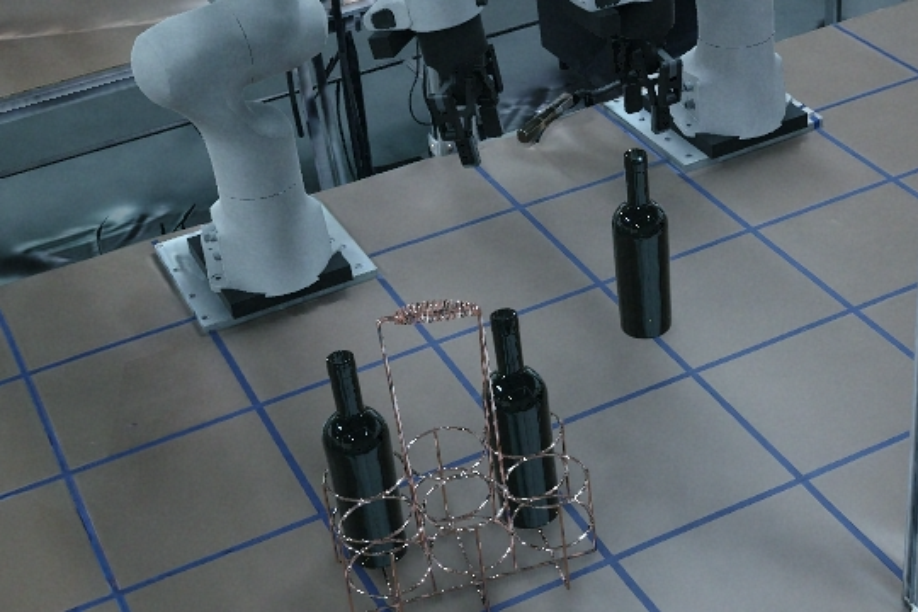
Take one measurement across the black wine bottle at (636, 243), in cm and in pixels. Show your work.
Actual size: about 7.0 cm
Endpoints: (612, 246), (669, 241)
Size in pixels = sqrt((669 - 612)^2 + (246 - 241)^2) = 57 px
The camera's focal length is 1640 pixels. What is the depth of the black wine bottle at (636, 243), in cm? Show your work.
Depth = focal length * actual size / size in pixels = 1640 * 7.0 / 57 = 201.4 cm
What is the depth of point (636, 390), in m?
1.99
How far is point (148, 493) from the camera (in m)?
1.91
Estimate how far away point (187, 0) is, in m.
3.15
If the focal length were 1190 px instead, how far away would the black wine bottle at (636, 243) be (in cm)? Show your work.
Depth = focal length * actual size / size in pixels = 1190 * 7.0 / 57 = 146.1 cm
